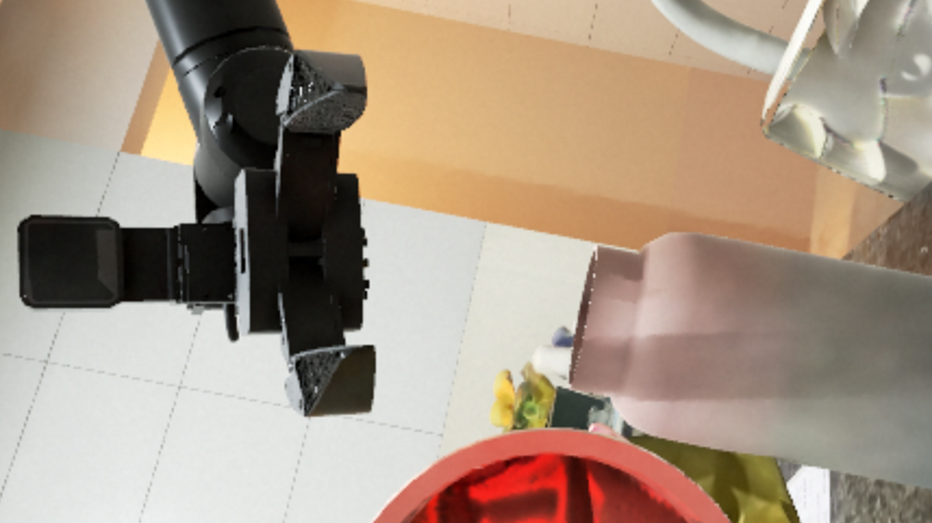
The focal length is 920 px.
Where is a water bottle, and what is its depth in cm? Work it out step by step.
Location: (852, 400)
Edges: (830, 470), (870, 264)
Size in pixels = sqrt((870 - 830)**2 + (470 - 264)**2) = 210 px
Physical size ~ 9.9 cm
Depth = focal length * physical size / size in pixels = 920 * 9.9 / 210 = 43.4 cm
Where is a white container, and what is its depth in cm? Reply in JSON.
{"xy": [878, 87], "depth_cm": 64.9}
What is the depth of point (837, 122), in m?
0.702
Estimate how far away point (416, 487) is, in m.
0.170
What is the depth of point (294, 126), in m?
0.408
